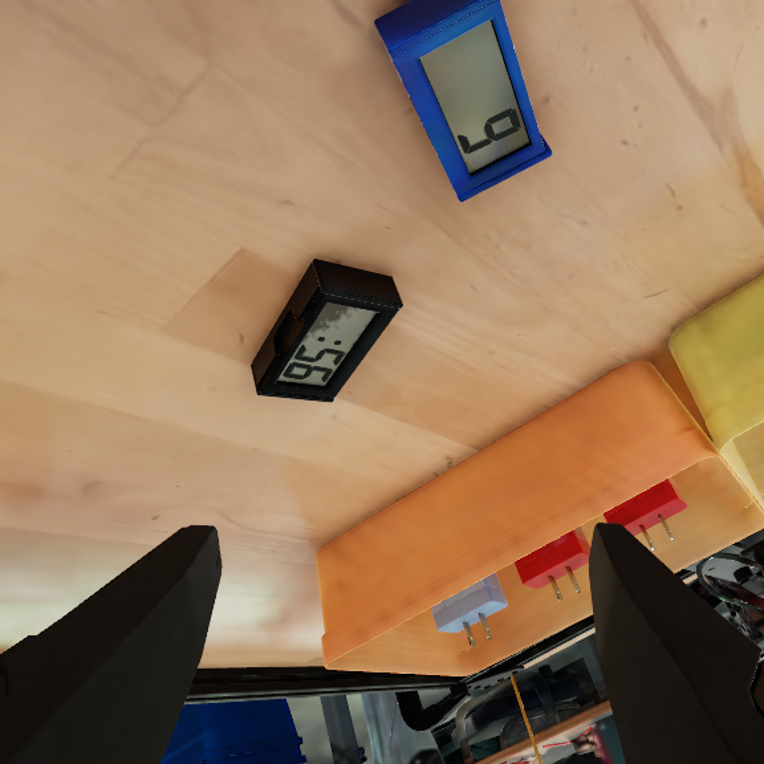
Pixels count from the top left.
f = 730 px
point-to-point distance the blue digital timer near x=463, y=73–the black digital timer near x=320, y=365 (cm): 12.7
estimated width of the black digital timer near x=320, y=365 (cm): 3.6
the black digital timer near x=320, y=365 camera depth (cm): 28.5
